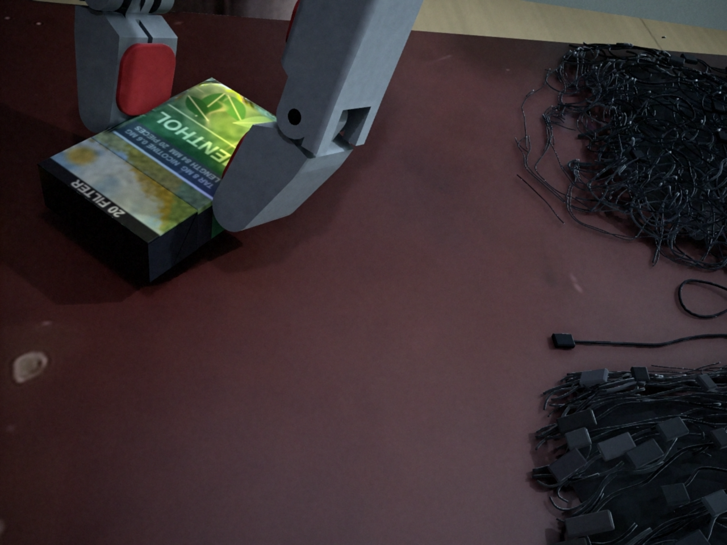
(1) distance from camera to the green cigarette pack at <142, 202> (millimeters)? Reply in plain English.
Solution: The camera is 295 millimeters from the green cigarette pack at <142, 202>.
(2) Q: distance between the small black block at <565, 340> and the spot at pixel <571, 394> (millimeters)? Reply in plain English.
Solution: roughly 25 millimeters
(3) Say the depth of the small black block at <565, 340>. In millimeters, please. Reply in plain English.
Solution: It's roughly 327 millimeters from the lens.
(4) Straight-line distance, the green cigarette pack at <142, 202> to the spot at pixel <569, 466> (millimeters)? Reply in plain English.
Solution: Just about 191 millimeters.
